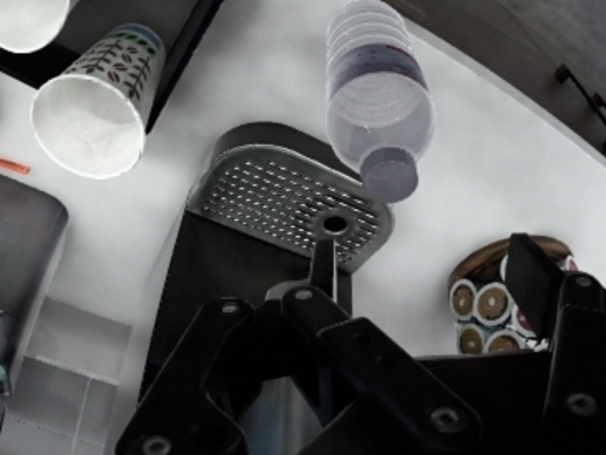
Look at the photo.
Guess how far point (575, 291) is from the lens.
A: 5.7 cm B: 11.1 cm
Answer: B
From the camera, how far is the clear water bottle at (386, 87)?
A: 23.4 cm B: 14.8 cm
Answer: A
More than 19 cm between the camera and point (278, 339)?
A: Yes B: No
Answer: B
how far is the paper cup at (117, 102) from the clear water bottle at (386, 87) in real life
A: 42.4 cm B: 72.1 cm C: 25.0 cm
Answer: C
